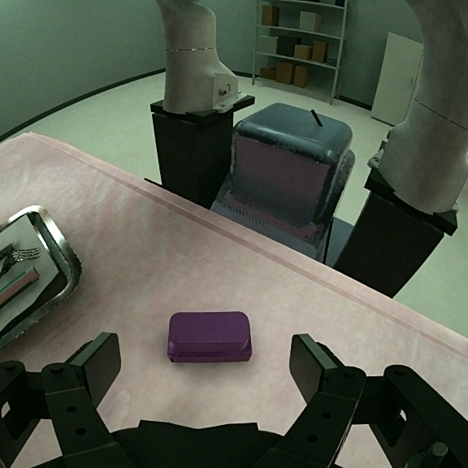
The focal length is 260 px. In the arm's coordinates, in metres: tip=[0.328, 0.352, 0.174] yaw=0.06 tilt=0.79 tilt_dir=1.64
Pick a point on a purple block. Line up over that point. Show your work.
Purple block: at (216, 345)
Where the gripper would land: (208, 379)
Gap right in the picture ≈ 0.007 m
Gap up in the picture ≈ 0.018 m
Picture right, in the arm's axes = (cos(yaw), sin(yaw)) = (cos(0.06), sin(0.06)) = (0.998, 0.060)
Picture up, in the arm's axes = (-sin(yaw), cos(yaw)) = (-0.060, 0.998)
Move = gap right · picture right + gap up · picture up = 0.007 · (0.998, 0.060) + 0.018 · (-0.060, 0.998) = (0.006, 0.018) m
Target = tip + move = (0.328, 0.352) + (0.006, 0.018) = (0.334, 0.370) m
Distance to move = √(0.006² + 0.018²) = 0.019 m
Lined up to begin with (within 0.02 m)? 0.019 < 0.02, so yes
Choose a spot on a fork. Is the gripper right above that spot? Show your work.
Fork: at (8, 265)
Where the gripper would land: (208, 379)
Gap right in the picture ≈ -0.226 m
Gap up in the picture ≈ 0.091 m
Picture right, in the arm's axes = (cos(yaw), sin(yaw)) = (cos(0.06), sin(0.06)) = (0.998, 0.060)
Picture up, in the arm's axes = (-sin(yaw), cos(yaw)) = (-0.060, 0.998)
Move = gap right · picture right + gap up · picture up = -0.226 · (0.998, 0.060) + 0.091 · (-0.060, 0.998) = (-0.231, 0.077) m
Target = tip + move = (0.328, 0.352) + (-0.231, 0.077) = (0.097, 0.429) m
Distance to move = √((-0.231)² + 0.077²) = 0.243 m
Lined up (within 0.02 m)? 0.243 ≥ 0.02, so no
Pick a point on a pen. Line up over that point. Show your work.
Pen: at (10, 247)
Where the gripper would land: (208, 379)
Gap right in the picture ≈ -0.247 m
Gap up in the picture ≈ 0.123 m
Picture right, in the arm's axes = (cos(yaw), sin(yaw)) = (cos(0.06), sin(0.06)) = (0.998, 0.060)
Picture up, in the arm's axes = (-sin(yaw), cos(yaw)) = (-0.060, 0.998)
Move = gap right · picture right + gap up · picture up = -0.247 · (0.998, 0.060) + 0.123 · (-0.060, 0.998) = (-0.254, 0.108) m
Target = tip + move = (0.328, 0.352) + (-0.254, 0.108) = (0.074, 0.460) m
Distance to move = √((-0.254)² + 0.108²) = 0.276 m
Lined up to begin with (within 0.02 m)? 0.276 ≥ 0.02, so no
